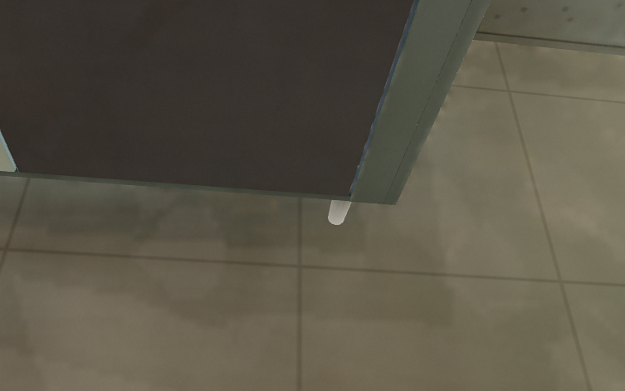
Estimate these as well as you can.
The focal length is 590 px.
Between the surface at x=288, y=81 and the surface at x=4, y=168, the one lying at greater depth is the surface at x=4, y=168.
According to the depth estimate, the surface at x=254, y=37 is 57.5 centimetres from the camera.
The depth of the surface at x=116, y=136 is 69.5 centimetres.
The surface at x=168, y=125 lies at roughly 68.0 centimetres from the camera.
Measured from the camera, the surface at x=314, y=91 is 63.6 centimetres away.
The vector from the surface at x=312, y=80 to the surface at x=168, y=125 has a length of 18.0 centimetres.
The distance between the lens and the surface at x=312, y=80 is 62.2 centimetres.
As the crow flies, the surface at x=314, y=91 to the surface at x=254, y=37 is 9.4 centimetres.
